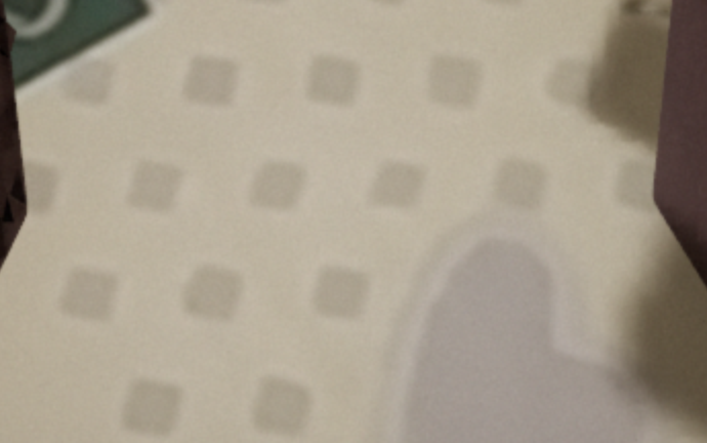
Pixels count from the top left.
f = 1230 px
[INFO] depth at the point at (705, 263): 9 centimetres
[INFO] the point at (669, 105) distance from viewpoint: 10 centimetres
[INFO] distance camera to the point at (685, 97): 9 centimetres
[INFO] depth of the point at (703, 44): 9 centimetres
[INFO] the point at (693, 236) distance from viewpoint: 9 centimetres
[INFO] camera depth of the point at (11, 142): 9 centimetres
